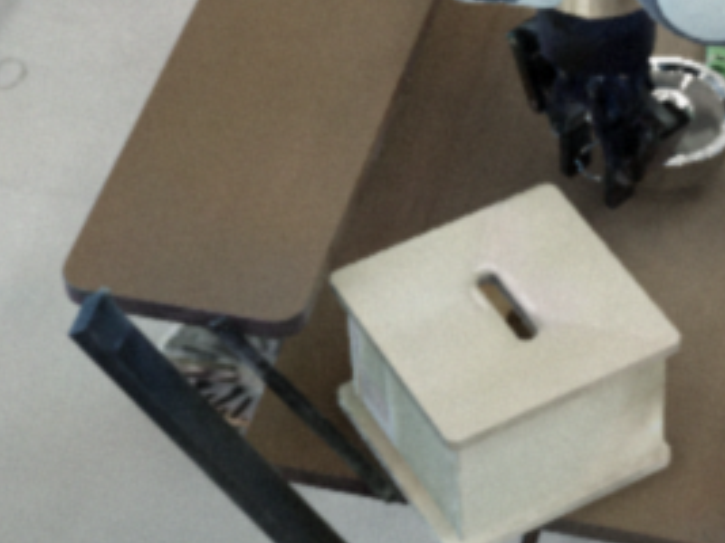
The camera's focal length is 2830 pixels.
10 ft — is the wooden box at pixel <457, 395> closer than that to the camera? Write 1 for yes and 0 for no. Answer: 1
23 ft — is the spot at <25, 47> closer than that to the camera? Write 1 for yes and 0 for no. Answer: 1
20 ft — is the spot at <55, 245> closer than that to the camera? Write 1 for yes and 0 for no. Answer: 1
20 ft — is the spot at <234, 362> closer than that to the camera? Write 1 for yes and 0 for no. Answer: 1
